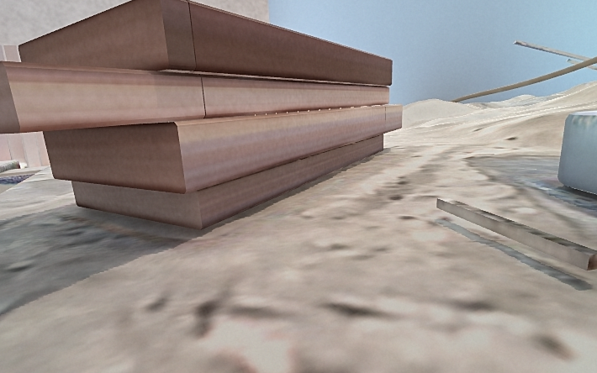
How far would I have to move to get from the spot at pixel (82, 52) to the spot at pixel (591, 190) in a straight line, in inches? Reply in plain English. Best guess: 6in.
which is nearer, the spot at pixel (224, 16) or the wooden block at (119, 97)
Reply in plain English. The wooden block at (119, 97) is in front.
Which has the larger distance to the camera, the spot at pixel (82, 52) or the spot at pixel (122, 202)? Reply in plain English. The spot at pixel (122, 202) is more distant.
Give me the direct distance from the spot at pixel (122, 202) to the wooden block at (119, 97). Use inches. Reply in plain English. Estimated: 2in.
